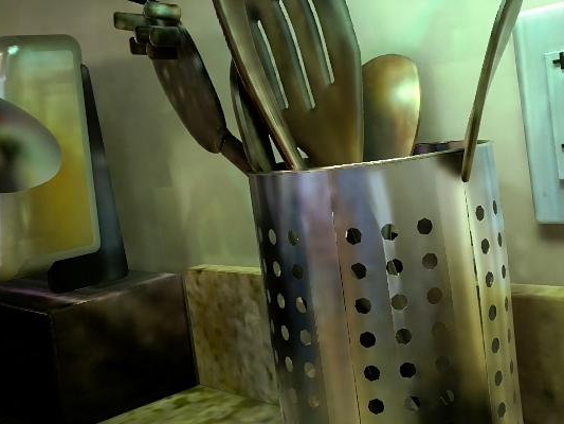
The camera sees the pasta server seen at 189,106 at a depth of 42.8 cm.
The estimated depth of the utensil holder seen at 456,335 from the camera is 35.2 cm.
Between the spatula seen at 234,21 and the surface at 349,297, the more distant from the lens is the spatula seen at 234,21.
The picture puts the surface at 512,234 at a depth of 44.1 cm.
As the crow flies, the pasta server seen at 189,106 to the utensil holder seen at 456,335 is 18.2 cm.
The surface at 231,207 has a depth from the camera of 63.0 cm.
